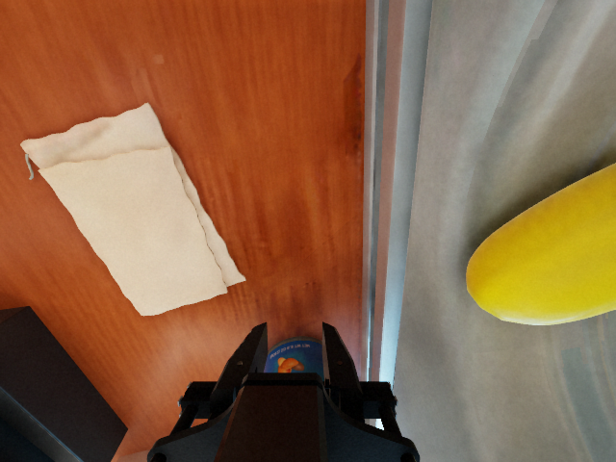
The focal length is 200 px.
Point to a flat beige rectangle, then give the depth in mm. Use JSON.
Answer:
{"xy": [147, 247], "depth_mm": 126}

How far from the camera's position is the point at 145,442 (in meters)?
0.21

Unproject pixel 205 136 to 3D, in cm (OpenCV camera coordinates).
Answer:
(-5.8, -5.3, 11.1)

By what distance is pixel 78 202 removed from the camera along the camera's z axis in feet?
0.36

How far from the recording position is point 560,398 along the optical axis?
7.6 cm

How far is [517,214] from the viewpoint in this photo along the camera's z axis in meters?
0.07

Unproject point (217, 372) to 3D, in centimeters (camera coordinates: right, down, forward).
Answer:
(-8.4, 13.2, 18.4)

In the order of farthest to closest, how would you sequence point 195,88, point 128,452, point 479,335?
point 128,452
point 195,88
point 479,335

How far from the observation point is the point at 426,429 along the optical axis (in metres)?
0.11

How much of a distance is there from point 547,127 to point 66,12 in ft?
0.62

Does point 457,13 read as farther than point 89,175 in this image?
No

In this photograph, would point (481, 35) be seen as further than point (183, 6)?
No

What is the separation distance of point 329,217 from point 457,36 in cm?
9.9

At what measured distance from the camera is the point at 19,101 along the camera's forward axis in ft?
0.31

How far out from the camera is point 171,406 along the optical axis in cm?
19.2

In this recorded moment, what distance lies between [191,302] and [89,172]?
0.10m

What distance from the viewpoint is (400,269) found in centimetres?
11.8

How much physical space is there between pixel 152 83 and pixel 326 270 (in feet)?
0.50
